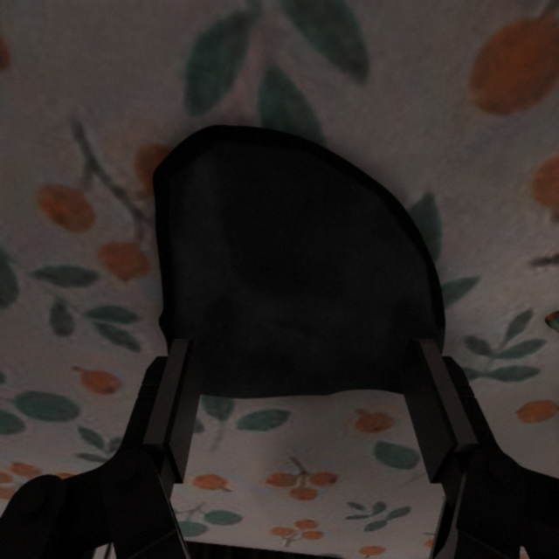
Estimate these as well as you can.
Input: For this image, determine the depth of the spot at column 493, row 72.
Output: About 120 millimetres.
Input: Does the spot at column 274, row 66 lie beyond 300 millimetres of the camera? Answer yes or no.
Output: No
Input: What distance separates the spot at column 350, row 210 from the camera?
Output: I'd say 138 millimetres.
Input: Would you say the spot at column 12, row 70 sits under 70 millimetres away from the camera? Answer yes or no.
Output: No
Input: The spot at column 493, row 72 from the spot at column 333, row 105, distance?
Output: Just about 50 millimetres.
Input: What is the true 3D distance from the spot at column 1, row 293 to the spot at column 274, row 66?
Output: ~153 millimetres
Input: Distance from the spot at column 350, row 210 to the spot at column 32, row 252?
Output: The distance is about 131 millimetres.
